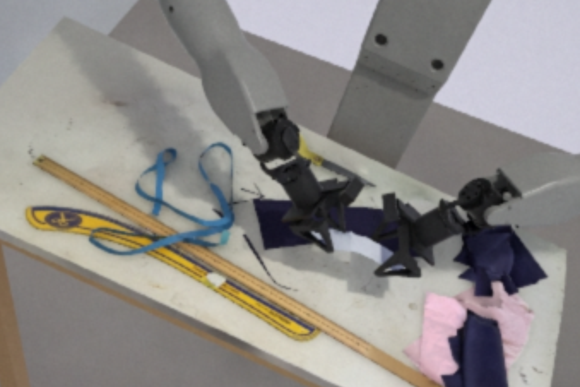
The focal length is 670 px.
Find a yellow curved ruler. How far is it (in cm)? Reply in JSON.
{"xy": [288, 322], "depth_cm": 122.0}
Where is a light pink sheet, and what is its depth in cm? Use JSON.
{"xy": [437, 336], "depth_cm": 127.5}
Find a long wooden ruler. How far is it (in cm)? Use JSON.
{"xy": [397, 367], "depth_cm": 121.7}
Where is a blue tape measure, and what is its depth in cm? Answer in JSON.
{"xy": [224, 225], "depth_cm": 131.0}
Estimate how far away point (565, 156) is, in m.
1.098
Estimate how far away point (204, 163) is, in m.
1.392
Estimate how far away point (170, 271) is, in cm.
122.9
